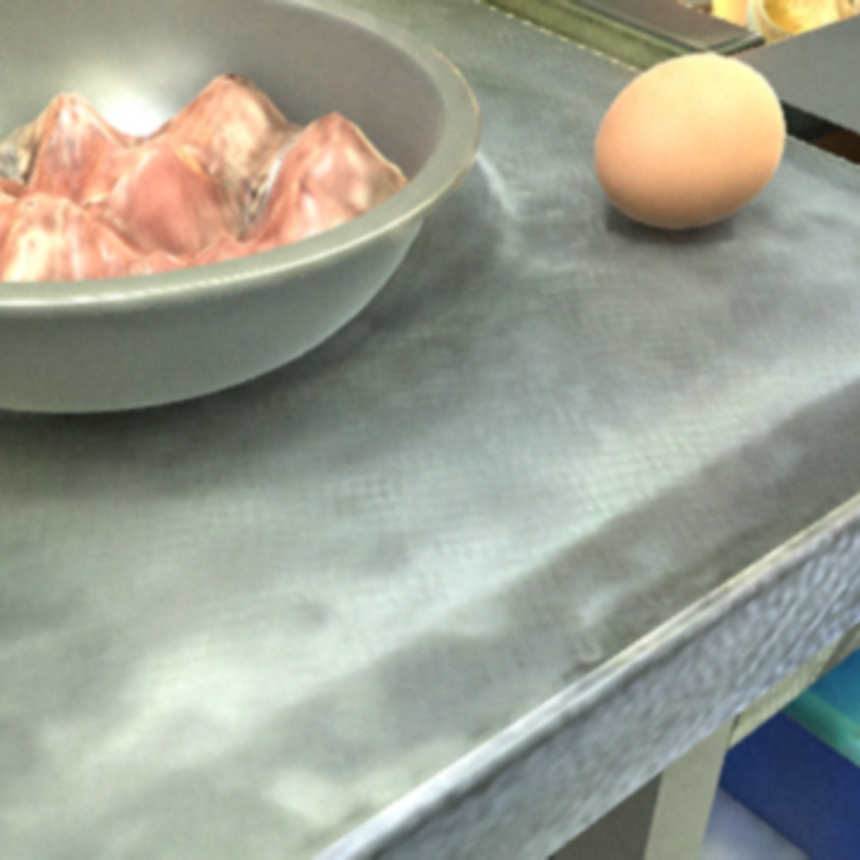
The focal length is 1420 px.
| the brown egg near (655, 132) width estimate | 4.8 cm |
